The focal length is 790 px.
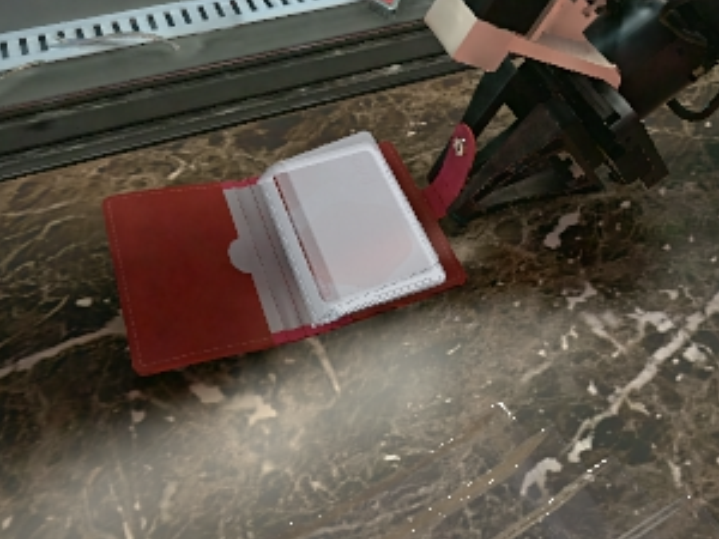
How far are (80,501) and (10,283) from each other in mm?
116

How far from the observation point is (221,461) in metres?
0.337

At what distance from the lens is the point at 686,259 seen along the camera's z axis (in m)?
0.400

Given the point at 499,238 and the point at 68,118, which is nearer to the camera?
the point at 499,238

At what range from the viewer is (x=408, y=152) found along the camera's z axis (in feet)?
1.461

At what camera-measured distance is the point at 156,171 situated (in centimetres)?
43.3

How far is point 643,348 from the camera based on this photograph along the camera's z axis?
14.49 inches

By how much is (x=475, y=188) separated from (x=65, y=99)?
248 millimetres

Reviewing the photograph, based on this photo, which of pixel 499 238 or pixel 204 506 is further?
pixel 499 238

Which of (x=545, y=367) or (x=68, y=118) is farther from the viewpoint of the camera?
(x=68, y=118)

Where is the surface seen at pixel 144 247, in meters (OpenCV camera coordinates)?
(-0.099, -0.013, 0.385)

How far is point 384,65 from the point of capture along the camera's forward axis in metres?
0.494

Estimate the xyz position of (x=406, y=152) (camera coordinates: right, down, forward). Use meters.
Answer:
(0.028, -0.069, 0.445)

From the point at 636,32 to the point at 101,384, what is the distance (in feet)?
0.941

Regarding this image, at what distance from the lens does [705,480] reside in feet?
1.084

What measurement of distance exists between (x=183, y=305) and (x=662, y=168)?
23.5cm

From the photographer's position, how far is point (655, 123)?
18.26 inches
